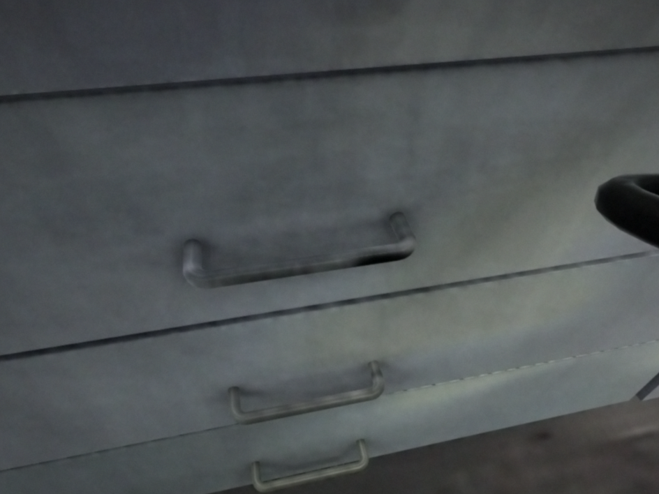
### Work out how far point (607, 118) is from the camera's viewpoint. Give it in mm.
About 205 mm

### Work out how far point (438, 142) is from the camera's viewpoint. Give it in mm.
About 194 mm

### Work out how far point (507, 190) is from the camera's viewpoint. Give it in mm.
About 224 mm

### Work out how far point (539, 123) is from the camera's viewpoint. Give it in mm.
About 198 mm

